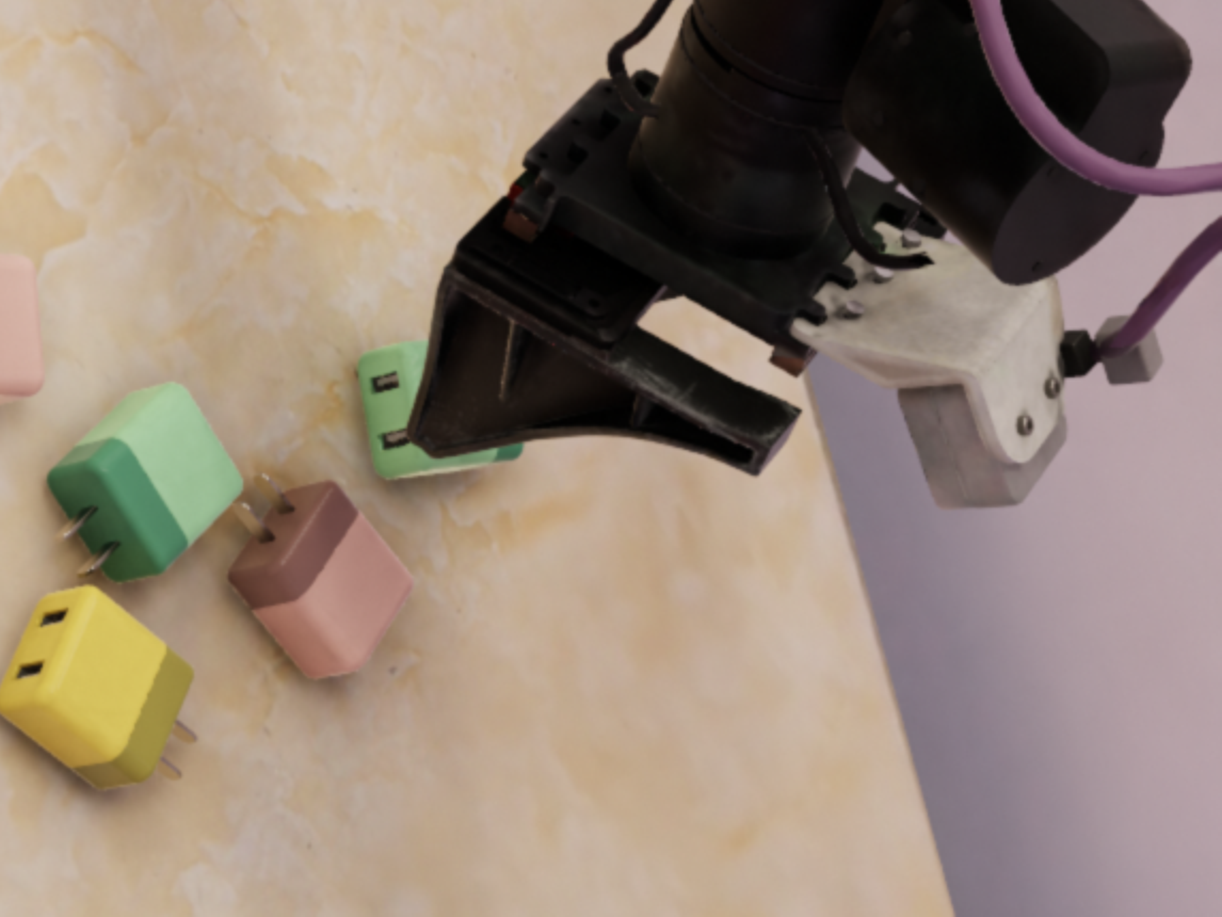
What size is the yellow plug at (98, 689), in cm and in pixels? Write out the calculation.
Physical size ≈ 5.2 cm
Edge pixels: (23, 631), (166, 742)
Apparent size = √((166 − 23)² + (742 − 631)²) = 181 px
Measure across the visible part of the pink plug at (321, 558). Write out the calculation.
Physical size ≈ 4.5 cm
Edge pixels: (255, 614), (368, 520)
Apparent size = √((368 − 255)² + (614 − 520)²) = 147 px
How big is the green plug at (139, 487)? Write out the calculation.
Physical size ≈ 5.2 cm
Edge pixels: (83, 543), (208, 422)
Apparent size = √((208 − 83)² + (543 − 422)²) = 174 px
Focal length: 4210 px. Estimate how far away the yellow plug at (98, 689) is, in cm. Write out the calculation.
Depth = focal length × physical size ÷ apparent size = 4210 × 5.2 ÷ 181 = 121.0 cm
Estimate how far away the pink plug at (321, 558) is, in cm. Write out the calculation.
Depth = focal length × physical size ÷ apparent size = 4210 × 4.5 ÷ 147 = 128.9 cm
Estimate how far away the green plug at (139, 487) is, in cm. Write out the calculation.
Depth = focal length × physical size ÷ apparent size = 4210 × 5.2 ÷ 174 = 125.8 cm
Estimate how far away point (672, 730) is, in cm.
141.0
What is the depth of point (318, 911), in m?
1.281
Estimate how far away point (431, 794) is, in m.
1.325
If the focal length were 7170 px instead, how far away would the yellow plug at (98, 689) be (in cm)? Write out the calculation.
Depth = focal length × physical size ÷ apparent size = 7170 × 5.2 ÷ 181 = 206.0 cm
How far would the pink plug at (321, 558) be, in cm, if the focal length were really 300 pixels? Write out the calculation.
Depth = focal length × physical size ÷ apparent size = 300 × 4.5 ÷ 147 = 9.2 cm
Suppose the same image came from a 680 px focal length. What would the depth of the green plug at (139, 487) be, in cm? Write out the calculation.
Depth = focal length × physical size ÷ apparent size = 680 × 5.2 ÷ 174 = 20.3 cm
